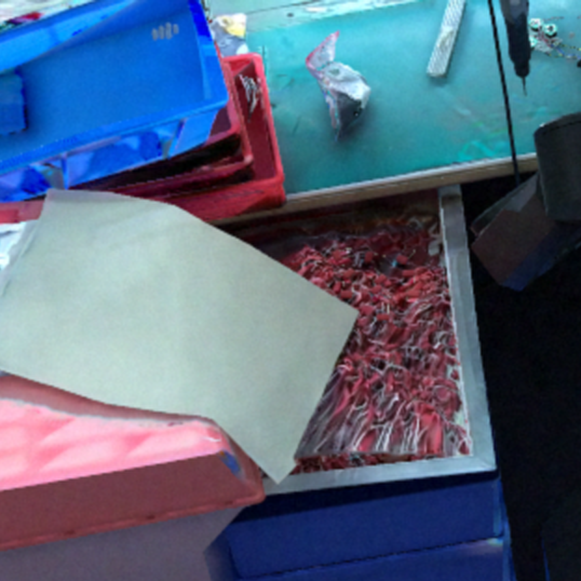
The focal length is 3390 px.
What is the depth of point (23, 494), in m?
4.273
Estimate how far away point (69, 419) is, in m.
4.317
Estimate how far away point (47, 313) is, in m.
4.409
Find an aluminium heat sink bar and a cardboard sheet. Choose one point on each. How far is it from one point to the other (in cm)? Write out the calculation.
Aluminium heat sink bar: at (451, 27), depth ≈ 478.3 cm
Cardboard sheet: at (94, 265), depth ≈ 445.9 cm
Gap across the image ≈ 61.3 cm
Depth gap = 478.3 - 445.9 = 32.4 cm
Straight-line distance = sqrt(gap across the image^2 + depth gap^2) = sqrt(61.3^2 + 32.4^2) = 69.3 cm
